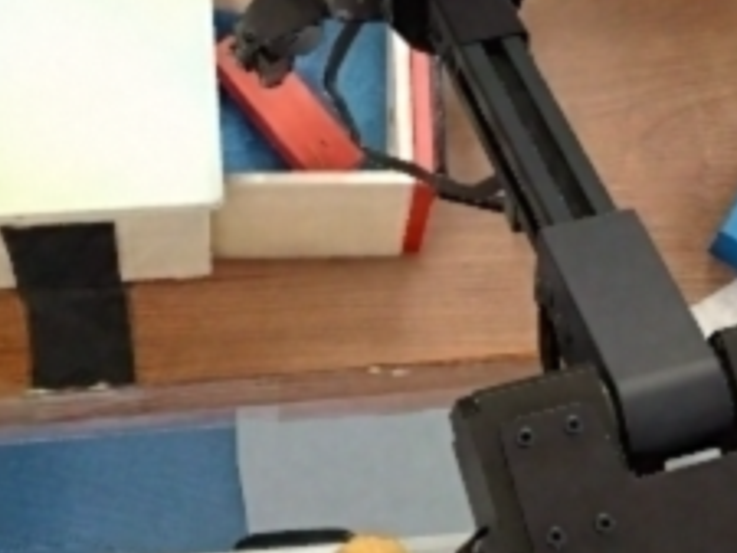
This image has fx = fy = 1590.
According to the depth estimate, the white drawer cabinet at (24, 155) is 697 millimeters from the camera.
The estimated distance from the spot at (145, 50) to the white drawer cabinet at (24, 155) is 73 millimeters.
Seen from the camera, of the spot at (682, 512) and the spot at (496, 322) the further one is the spot at (496, 322).
